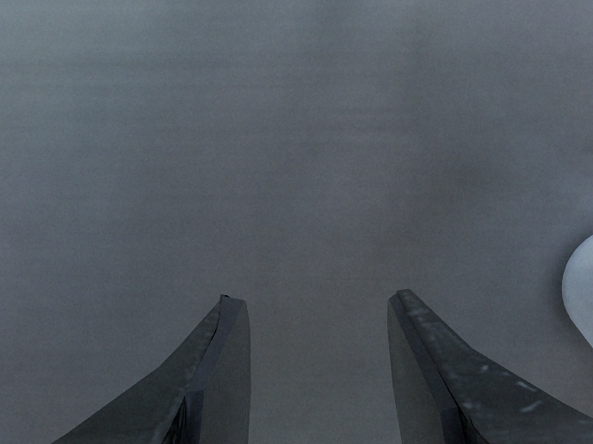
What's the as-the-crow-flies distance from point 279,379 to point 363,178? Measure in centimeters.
roughly 9.3 centimetres

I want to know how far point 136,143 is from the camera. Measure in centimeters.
roughly 31.6 centimetres

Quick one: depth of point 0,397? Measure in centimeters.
roughly 32.3 centimetres

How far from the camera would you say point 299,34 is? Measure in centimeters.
roughly 31.2 centimetres

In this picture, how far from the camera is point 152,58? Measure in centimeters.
roughly 31.5 centimetres

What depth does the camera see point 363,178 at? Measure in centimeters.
roughly 31.4 centimetres

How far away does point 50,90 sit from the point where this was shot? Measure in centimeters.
roughly 31.7 centimetres

